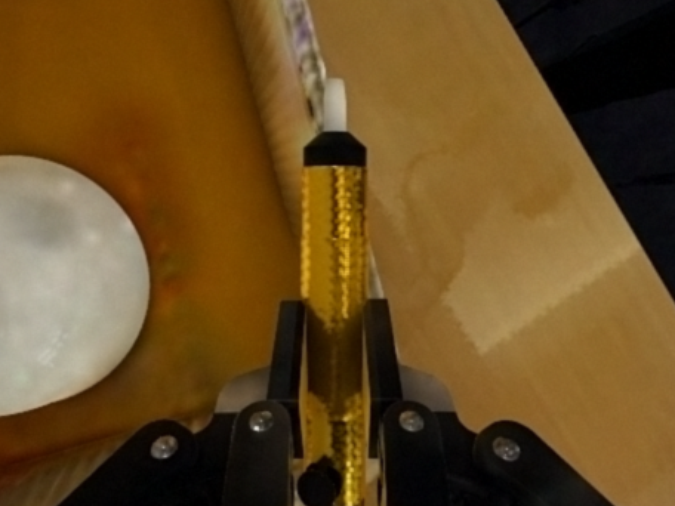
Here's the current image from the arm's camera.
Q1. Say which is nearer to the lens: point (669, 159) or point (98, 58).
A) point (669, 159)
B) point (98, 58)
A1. B

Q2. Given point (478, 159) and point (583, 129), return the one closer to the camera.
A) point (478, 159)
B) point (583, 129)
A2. A

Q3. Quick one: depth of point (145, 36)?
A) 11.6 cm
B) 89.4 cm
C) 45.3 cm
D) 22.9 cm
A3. D

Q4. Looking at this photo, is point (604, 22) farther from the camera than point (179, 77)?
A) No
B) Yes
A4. B

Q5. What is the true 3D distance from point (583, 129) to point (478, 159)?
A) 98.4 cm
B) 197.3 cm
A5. A

